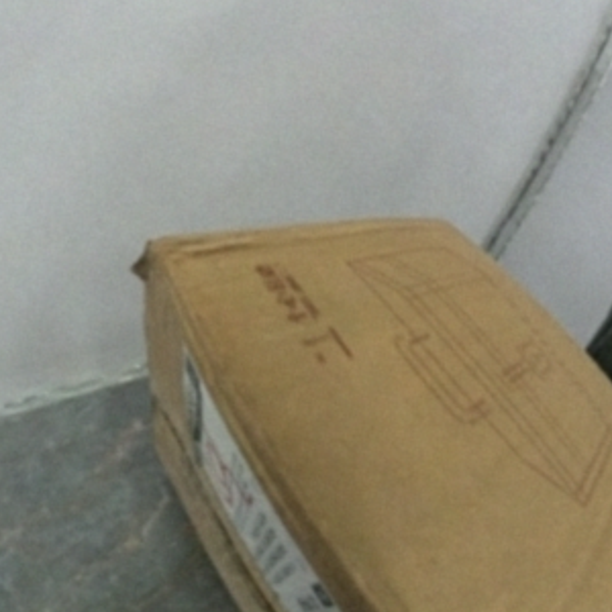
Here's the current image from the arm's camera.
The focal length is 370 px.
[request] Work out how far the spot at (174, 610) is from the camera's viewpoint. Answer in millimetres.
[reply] 160 millimetres
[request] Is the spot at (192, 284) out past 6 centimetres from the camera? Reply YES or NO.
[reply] YES
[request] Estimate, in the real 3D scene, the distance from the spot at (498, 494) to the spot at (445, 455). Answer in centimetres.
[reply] 1.9 centimetres
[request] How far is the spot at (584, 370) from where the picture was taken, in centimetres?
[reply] 14.3 centimetres
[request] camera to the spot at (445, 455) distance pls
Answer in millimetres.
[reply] 88 millimetres
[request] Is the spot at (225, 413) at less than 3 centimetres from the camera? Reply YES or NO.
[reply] NO
